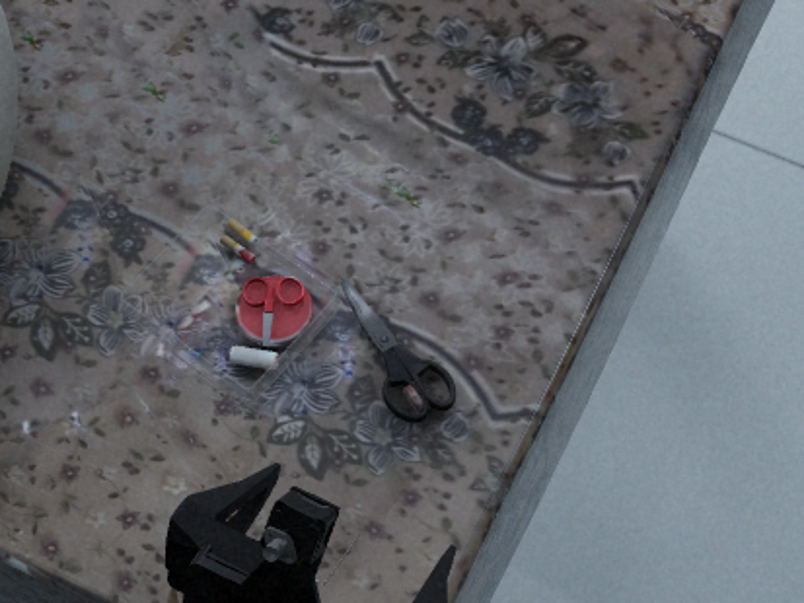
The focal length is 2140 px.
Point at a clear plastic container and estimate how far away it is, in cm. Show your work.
Location: (197, 298)
Endpoints: (161, 253), (299, 353)
Span in the image = √((299 - 161)² + (353 - 253)²) = 170 px
Physical span ≈ 10.9 cm
Depth = focal length × physical span / span in the image = 2140 × 10.9 / 170 = 137.2 cm
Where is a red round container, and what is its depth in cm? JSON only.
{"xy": [292, 316], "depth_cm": 130.4}
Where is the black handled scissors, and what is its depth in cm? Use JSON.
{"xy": [405, 370], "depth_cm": 128.9}
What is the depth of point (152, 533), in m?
1.25
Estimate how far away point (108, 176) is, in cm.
135.4
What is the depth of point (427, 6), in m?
1.42
